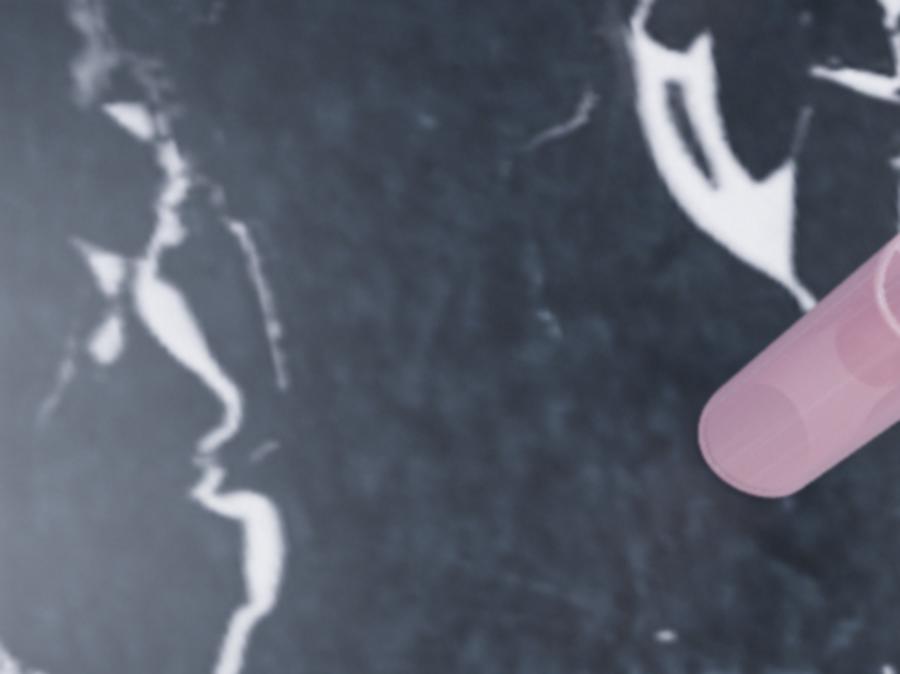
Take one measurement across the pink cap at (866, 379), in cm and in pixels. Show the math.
Real size ≈ 1.2 cm
Endpoints: (813, 308), (897, 421)
Size in the image = √((897 − 813)² + (421 − 308)²) = 141 px
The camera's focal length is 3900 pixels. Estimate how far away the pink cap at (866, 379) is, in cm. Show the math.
Depth = focal length × real size / size in the image = 3900 × 1.2 / 141 = 33.2 cm
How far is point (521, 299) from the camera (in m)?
0.35
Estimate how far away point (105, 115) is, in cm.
33.7
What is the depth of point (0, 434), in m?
0.32
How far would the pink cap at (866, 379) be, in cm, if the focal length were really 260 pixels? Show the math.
Depth = focal length × real size / size in the image = 260 × 1.2 / 141 = 2.2 cm
